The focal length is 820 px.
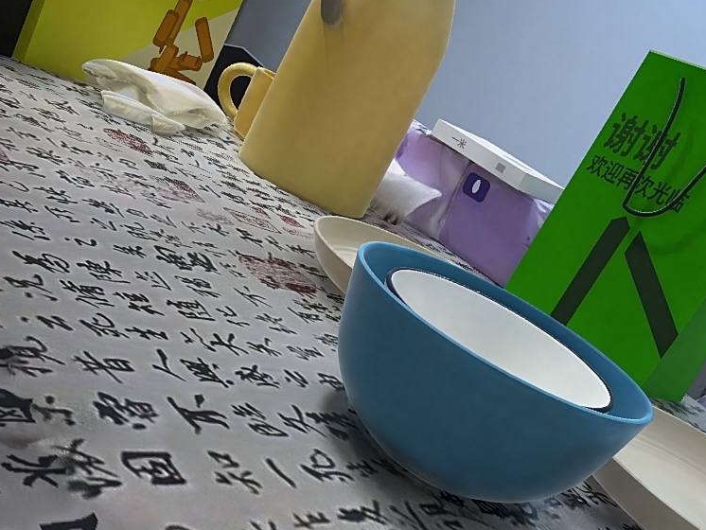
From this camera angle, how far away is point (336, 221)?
2.018 feet

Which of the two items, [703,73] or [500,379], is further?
[703,73]

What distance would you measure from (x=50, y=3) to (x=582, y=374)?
56.3 cm

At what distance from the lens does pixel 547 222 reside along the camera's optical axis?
78.3cm

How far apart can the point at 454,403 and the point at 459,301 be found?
0.121 meters

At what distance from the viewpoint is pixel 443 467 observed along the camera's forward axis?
0.322 m

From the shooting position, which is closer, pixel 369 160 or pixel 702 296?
pixel 702 296

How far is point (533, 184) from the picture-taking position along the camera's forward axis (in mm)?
824

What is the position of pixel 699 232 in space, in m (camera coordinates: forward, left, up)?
(0.688, -0.293, 0.028)

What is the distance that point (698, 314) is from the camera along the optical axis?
0.680 meters

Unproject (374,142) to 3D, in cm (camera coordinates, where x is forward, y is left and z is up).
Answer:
(75.8, -2.0, 11.4)

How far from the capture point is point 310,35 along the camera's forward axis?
744 mm

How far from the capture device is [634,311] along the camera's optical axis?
2.318 feet

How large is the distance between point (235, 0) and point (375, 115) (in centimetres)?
23.3

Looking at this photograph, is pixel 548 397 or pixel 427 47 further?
pixel 427 47

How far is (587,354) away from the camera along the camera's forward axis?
41.1cm

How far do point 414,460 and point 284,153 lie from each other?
18.44 inches

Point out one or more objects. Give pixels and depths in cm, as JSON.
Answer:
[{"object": "white glove", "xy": [134, 96], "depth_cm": 75.2}, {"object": "blue bowl", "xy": [461, 451], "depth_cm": 31.2}, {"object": "yellow thermos jug", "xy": [354, 79], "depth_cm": 73.0}, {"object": "flat white box", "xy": [482, 149], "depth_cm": 84.6}]
